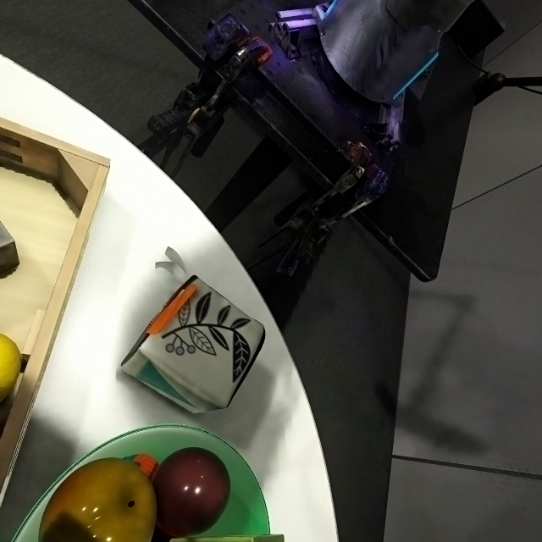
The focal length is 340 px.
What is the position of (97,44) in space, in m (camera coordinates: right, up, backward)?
(-0.646, 0.845, -1.262)

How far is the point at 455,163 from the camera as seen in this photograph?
656mm

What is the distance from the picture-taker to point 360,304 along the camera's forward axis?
1.529 metres

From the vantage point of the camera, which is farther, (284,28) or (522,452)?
(522,452)

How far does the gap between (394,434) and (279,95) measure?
1380 millimetres

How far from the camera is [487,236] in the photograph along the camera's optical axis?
1499 mm

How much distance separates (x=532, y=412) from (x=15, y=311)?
51.29 inches

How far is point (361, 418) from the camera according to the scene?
1.321m

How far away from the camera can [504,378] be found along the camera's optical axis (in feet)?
3.715

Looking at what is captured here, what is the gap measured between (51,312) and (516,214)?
1713 mm

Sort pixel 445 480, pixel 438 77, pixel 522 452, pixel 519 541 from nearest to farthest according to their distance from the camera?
pixel 438 77, pixel 519 541, pixel 522 452, pixel 445 480

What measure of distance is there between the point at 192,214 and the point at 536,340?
4.082ft

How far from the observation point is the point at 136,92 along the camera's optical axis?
128.1 cm

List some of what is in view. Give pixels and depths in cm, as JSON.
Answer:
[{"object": "dark red plum", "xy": [193, 510], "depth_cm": 21.0}]

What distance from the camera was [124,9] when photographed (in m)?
1.383

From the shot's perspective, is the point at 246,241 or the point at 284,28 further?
the point at 246,241

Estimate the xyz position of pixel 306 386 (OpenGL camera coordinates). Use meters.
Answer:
(0.129, -0.424, -1.240)

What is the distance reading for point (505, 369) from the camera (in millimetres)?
1146
